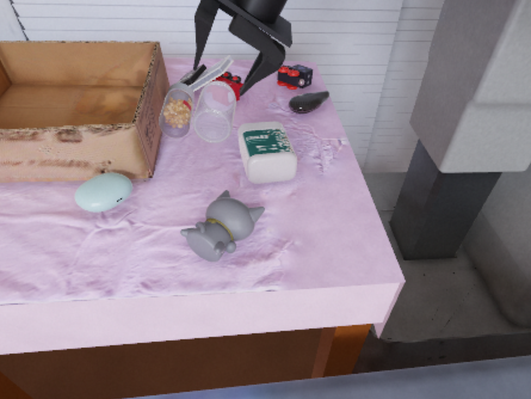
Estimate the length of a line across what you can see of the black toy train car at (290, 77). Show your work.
Real span ≈ 6.3 cm
Edge pixels: (277, 77), (312, 77)
Apparent span = 312 - 277 = 35 px
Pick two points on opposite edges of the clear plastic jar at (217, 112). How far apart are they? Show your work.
Real span ≈ 5.0 cm
Edge pixels: (195, 109), (233, 115)
Apparent span = sqrt((233 - 195)^2 + (115 - 109)^2) = 38 px
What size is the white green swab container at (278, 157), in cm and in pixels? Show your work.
Real span ≈ 6.4 cm
Edge pixels: (242, 158), (294, 152)
Apparent span = sqrt((294 - 242)^2 + (158 - 152)^2) = 52 px
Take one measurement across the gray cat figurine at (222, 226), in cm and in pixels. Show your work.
Real span ≈ 7.1 cm
Edge pixels: (194, 253), (246, 205)
Apparent span = sqrt((246 - 194)^2 + (253 - 205)^2) = 71 px
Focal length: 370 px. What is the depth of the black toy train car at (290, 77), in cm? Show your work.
Depth = focal length * real span / apparent span = 370 * 6.3 / 35 = 66.6 cm
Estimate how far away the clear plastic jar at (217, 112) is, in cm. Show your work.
Depth = focal length * real span / apparent span = 370 * 5.0 / 38 = 48.7 cm
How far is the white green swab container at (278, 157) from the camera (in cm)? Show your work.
Depth = focal length * real span / apparent span = 370 * 6.4 / 52 = 45.5 cm
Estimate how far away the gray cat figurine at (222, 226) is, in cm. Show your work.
Depth = focal length * real span / apparent span = 370 * 7.1 / 71 = 37.0 cm
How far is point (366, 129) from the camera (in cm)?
109.5
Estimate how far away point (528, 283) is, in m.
0.641
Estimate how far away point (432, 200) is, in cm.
67.2
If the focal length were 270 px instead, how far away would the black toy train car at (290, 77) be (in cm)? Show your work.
Depth = focal length * real span / apparent span = 270 * 6.3 / 35 = 48.6 cm
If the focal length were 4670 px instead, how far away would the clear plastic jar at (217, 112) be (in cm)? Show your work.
Depth = focal length * real span / apparent span = 4670 * 5.0 / 38 = 614.5 cm
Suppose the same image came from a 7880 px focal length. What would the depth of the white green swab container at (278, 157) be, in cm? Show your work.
Depth = focal length * real span / apparent span = 7880 * 6.4 / 52 = 969.8 cm
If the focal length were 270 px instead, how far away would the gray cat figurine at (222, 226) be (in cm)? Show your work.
Depth = focal length * real span / apparent span = 270 * 7.1 / 71 = 27.0 cm
